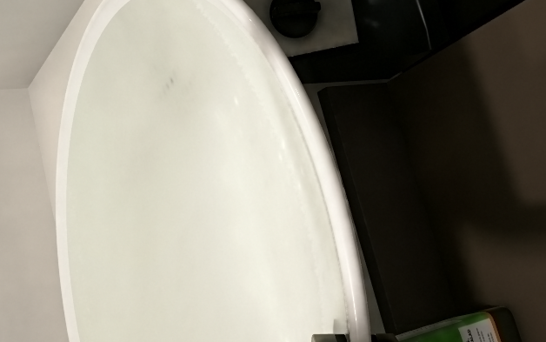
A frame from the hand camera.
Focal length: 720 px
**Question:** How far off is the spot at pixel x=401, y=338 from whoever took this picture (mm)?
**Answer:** 753

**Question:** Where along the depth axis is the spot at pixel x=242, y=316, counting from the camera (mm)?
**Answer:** 227

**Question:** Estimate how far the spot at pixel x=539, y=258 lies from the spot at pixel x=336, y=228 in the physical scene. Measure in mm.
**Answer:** 711

